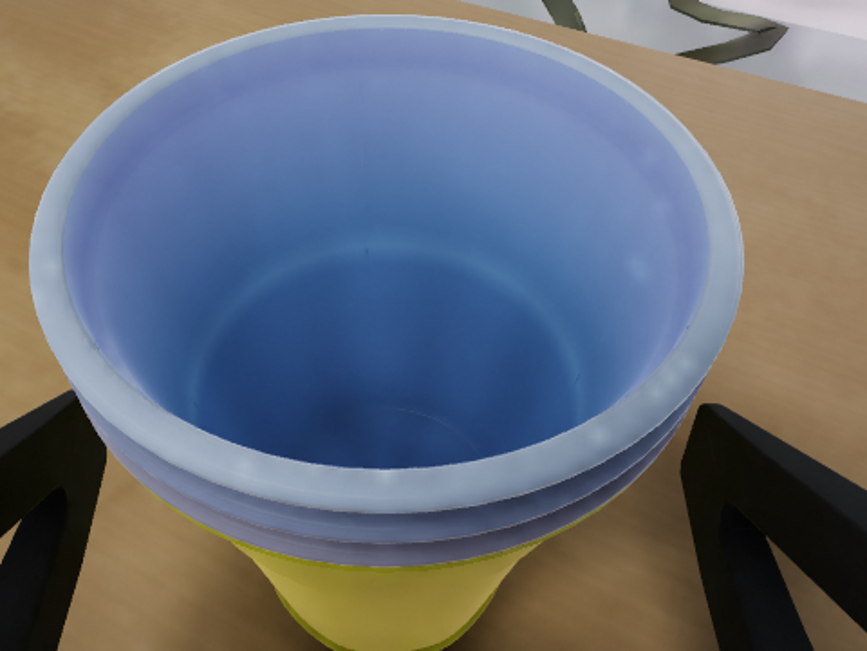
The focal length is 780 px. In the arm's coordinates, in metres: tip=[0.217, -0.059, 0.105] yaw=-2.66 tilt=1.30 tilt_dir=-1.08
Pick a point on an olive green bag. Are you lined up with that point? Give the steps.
Olive green bag: pixel (750, 46)
Spot straight below the gripper: (392, 507)
Gap right in the image ≈ 0.157 m
Gap up in the image ≈ 0.259 m
Image right, in the arm's axes = (cos(yaw), sin(yaw)) = (cos(-2.66), sin(-2.66)) = (-0.886, -0.463)
Image up, in the arm's axes = (-sin(yaw), cos(yaw)) = (0.463, -0.886)
Move = gap right · image right + gap up · image up = 0.157 · (-0.886, -0.463) + 0.259 · (0.463, -0.886) = (-0.019, -0.302) m
Target = tip + move = (0.217, -0.059) + (-0.019, -0.302) = (0.198, -0.361) m
Distance to move = √((-0.019)² + (-0.302)²) = 0.303 m
Lined up (within 0.02 m)? 0.303 ≥ 0.02, so no
